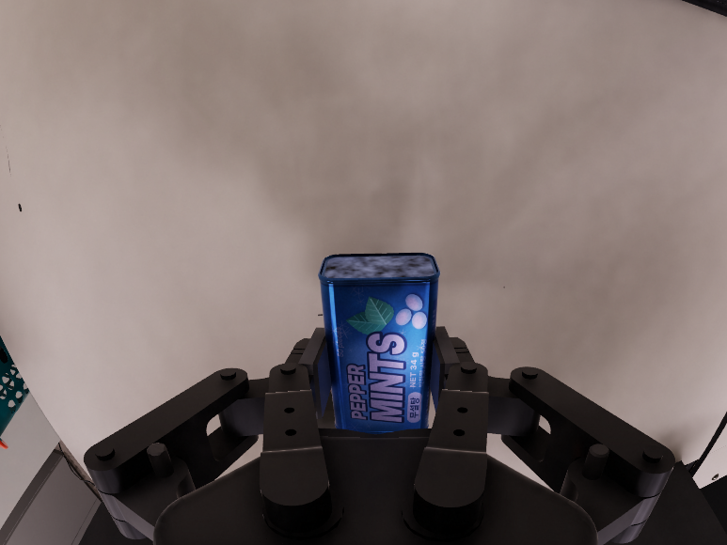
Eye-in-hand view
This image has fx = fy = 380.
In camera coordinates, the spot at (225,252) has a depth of 20.7 centimetres.
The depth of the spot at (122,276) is 21.9 centimetres.
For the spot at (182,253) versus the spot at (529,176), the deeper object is the spot at (182,253).
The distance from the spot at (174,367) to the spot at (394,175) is 20.5 centimetres.
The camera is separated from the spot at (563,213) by 18.9 centimetres.
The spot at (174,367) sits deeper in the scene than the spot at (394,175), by 6.3 centimetres.
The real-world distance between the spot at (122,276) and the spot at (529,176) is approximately 25.7 centimetres.
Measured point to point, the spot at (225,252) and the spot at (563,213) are 19.3 centimetres apart.
